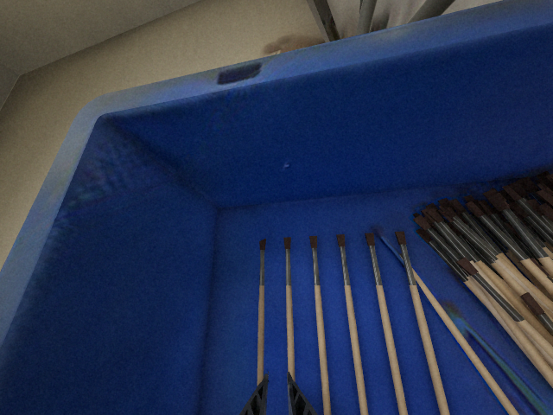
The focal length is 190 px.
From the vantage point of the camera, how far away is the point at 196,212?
0.543 ft

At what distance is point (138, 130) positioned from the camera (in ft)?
0.352

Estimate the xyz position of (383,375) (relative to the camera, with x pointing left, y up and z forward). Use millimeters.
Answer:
(-74, -117, 129)

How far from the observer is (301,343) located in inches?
5.67

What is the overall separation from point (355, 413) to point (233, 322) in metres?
0.104

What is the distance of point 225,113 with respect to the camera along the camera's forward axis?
0.097 meters

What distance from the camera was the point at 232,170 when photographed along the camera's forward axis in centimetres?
14.1

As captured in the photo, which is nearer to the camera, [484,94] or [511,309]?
[484,94]

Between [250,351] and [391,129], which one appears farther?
[250,351]

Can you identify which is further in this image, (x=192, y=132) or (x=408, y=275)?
(x=408, y=275)

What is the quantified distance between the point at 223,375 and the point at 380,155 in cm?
20.3

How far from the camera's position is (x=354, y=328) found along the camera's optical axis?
5.44 inches

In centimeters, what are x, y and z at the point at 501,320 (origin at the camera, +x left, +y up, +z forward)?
(-14.8, -7.4, 12.2)

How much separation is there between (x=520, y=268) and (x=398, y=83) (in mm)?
163

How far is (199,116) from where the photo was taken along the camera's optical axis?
3.88 inches

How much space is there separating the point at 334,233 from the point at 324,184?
45 millimetres

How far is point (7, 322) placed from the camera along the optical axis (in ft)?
0.212
